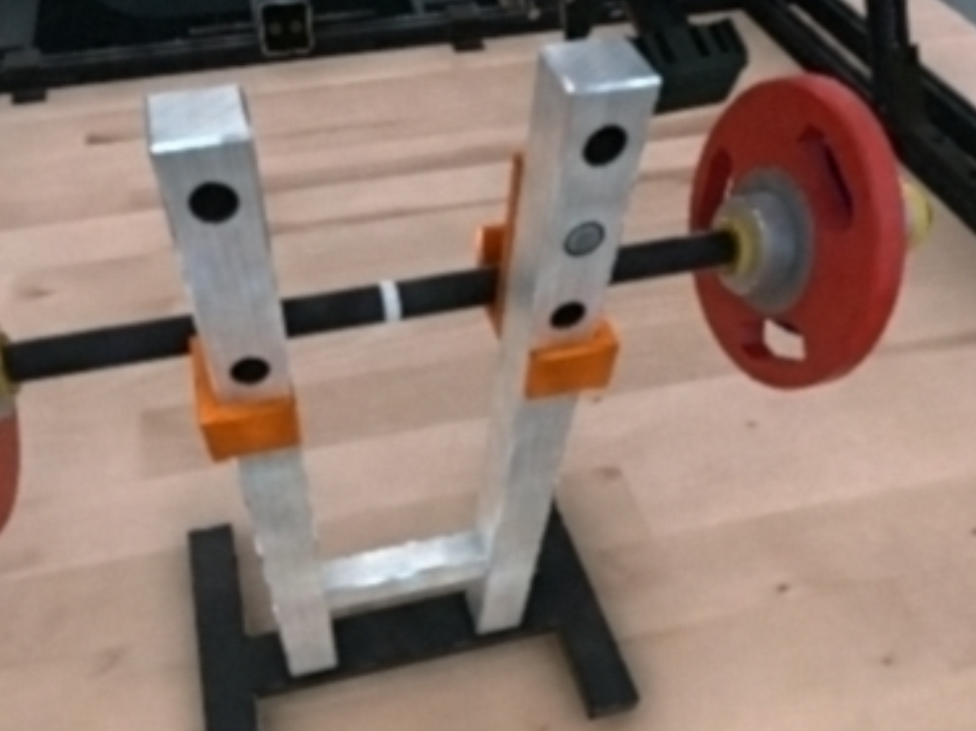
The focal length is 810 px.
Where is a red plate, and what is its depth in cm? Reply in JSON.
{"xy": [843, 274], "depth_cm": 22.6}
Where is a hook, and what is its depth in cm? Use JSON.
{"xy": [561, 361], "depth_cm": 22.0}
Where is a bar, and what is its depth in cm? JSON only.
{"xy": [748, 253], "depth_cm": 24.8}
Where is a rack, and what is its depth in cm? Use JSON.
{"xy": [516, 529], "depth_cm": 29.8}
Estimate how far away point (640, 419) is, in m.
0.457
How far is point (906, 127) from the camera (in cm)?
59.4
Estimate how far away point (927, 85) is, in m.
0.637
